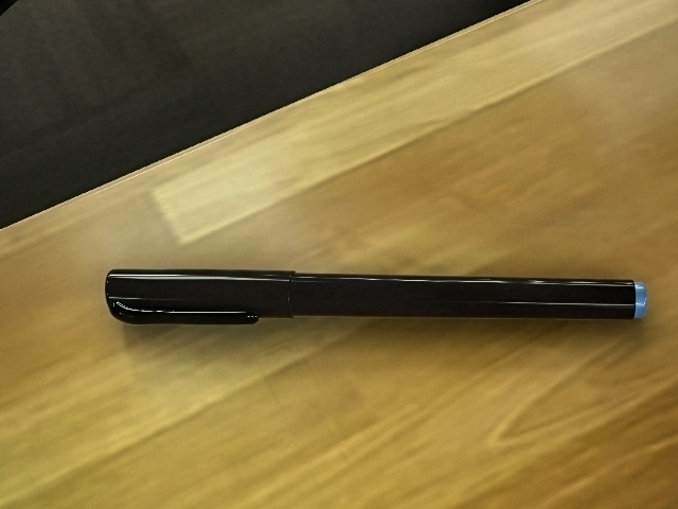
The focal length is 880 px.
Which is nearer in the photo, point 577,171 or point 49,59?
point 577,171

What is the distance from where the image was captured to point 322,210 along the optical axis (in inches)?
10.24

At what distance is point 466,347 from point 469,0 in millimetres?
1448

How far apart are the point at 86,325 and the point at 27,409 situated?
0.092 ft

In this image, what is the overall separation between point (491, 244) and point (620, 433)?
0.064 m

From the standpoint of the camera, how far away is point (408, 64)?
29.8 cm

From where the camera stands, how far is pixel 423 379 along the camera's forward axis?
219 millimetres

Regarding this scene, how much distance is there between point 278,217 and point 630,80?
0.120 m

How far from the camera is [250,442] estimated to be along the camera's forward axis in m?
0.214

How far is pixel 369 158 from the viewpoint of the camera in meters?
0.271

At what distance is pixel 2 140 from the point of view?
150.2 cm

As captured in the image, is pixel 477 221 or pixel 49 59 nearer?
pixel 477 221

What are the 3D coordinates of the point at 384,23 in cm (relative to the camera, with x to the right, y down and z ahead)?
(8.0, -40.8, 156.6)

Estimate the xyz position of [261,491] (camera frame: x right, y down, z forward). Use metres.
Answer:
(-0.018, 0.055, 0.206)

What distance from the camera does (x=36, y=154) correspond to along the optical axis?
57.77 inches

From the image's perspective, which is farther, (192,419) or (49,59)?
(49,59)

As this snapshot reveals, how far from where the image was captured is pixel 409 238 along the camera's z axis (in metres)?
0.249

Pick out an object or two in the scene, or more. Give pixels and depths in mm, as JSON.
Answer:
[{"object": "black marker", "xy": [467, 291], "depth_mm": 221}]
